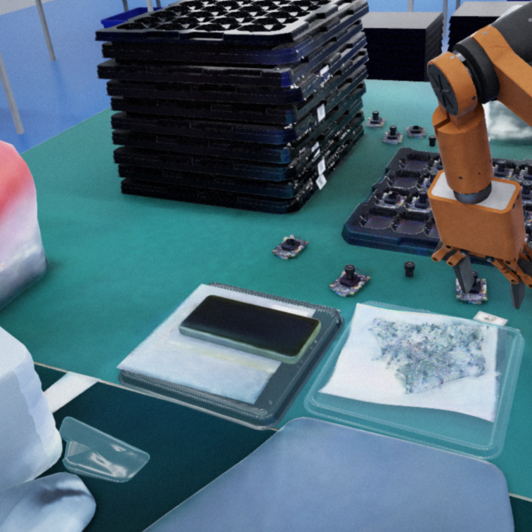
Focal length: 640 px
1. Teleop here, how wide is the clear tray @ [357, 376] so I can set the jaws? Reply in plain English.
That'd be about 20.5 cm.
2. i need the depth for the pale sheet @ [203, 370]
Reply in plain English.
The depth is 73.0 cm.
